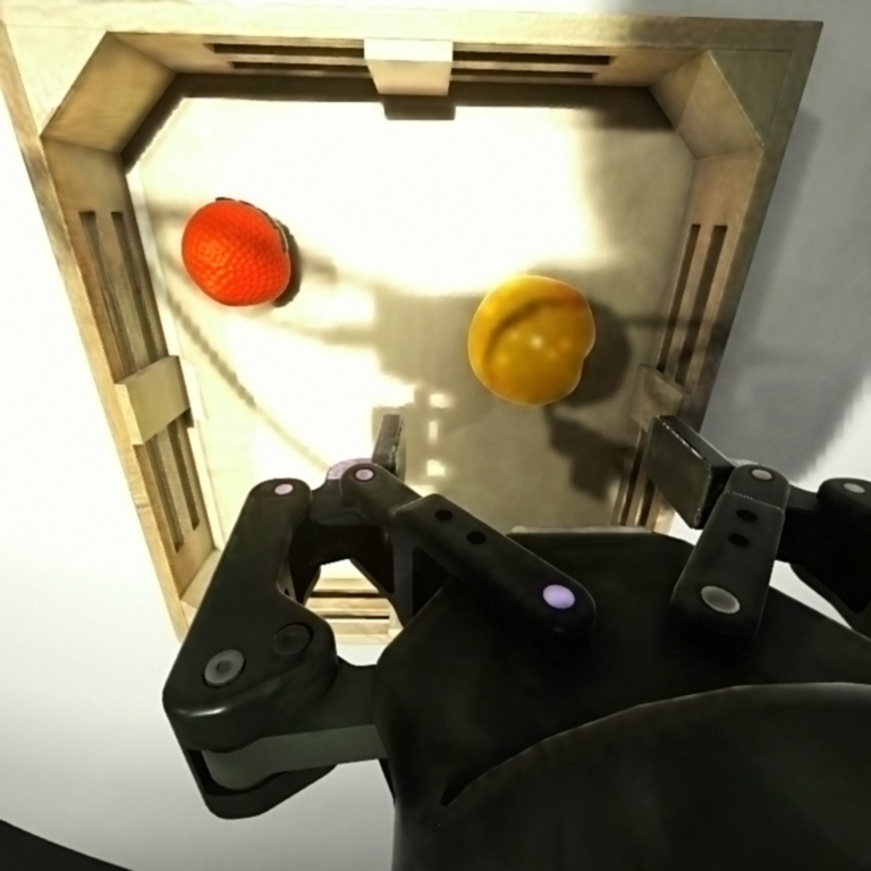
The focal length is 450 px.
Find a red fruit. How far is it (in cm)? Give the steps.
Pixel: (258, 264)
Edge pixels: (235, 201), (235, 305)
Size in pixels = 305 − 201 = 104 px
True size ≈ 4.3 cm
Depth = focal length × true size ÷ size in pixels = 450 × 4.3 ÷ 104 = 18.6 cm
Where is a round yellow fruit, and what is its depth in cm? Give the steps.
Pixel: (521, 324)
Edge pixels: (510, 401), (550, 279)
Size in pixels = √((550 − 510)² + (401 − 279)²) = 128 px
True size ≈ 5.6 cm
Depth = focal length × true size ÷ size in pixels = 450 × 5.6 ÷ 128 = 19.7 cm
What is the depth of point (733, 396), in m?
0.267
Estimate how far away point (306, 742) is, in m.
0.066
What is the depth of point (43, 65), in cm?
15.4
